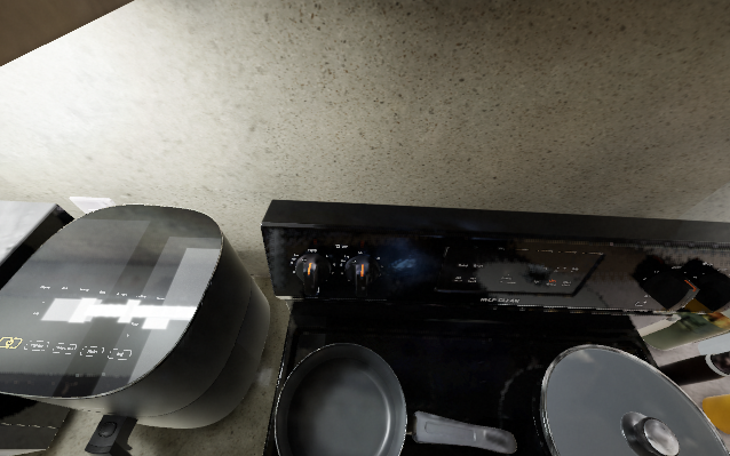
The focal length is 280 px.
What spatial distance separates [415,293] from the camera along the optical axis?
452mm

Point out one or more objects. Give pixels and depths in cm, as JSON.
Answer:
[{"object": "black air fryer", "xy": [171, 303], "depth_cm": 34.7}, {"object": "dark grey saucepan", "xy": [315, 422], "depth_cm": 46.7}]

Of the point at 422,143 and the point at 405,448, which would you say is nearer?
the point at 422,143

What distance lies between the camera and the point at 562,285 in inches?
17.50

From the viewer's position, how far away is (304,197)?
0.48 metres

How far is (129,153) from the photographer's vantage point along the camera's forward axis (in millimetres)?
418

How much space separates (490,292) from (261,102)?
440mm

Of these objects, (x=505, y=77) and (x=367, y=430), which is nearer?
(x=505, y=77)

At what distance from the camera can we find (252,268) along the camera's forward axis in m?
0.67

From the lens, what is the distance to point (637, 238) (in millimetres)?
395

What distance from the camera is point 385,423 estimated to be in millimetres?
471

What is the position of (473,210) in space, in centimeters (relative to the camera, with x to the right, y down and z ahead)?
(16.5, -2.6, 42.3)

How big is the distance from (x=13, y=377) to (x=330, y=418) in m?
0.40

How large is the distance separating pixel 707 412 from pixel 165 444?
1052 millimetres

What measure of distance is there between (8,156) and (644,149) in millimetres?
946

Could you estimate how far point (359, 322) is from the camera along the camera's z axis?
579 millimetres

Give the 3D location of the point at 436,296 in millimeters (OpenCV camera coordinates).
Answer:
(118, 113, 456)

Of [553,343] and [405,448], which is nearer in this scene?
[405,448]
